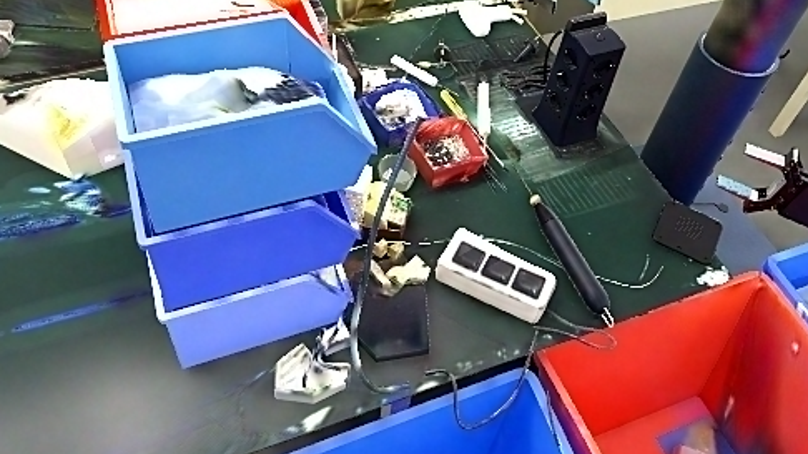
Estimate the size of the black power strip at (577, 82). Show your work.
Real size ≈ 25.1 cm
Opposite edges: (557, 146), (600, 12)
Size in pixels = √((600 - 557)² + (146 - 12)²) = 141 px
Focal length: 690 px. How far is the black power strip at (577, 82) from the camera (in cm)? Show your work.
Depth = focal length · real size / size in pixels = 690 · 25.1 / 141 = 122.8 cm
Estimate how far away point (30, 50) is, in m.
1.355
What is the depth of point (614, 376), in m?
1.227
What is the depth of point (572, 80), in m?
1.179
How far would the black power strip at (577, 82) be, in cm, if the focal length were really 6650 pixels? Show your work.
Depth = focal length · real size / size in pixels = 6650 · 25.1 / 141 = 1183.8 cm
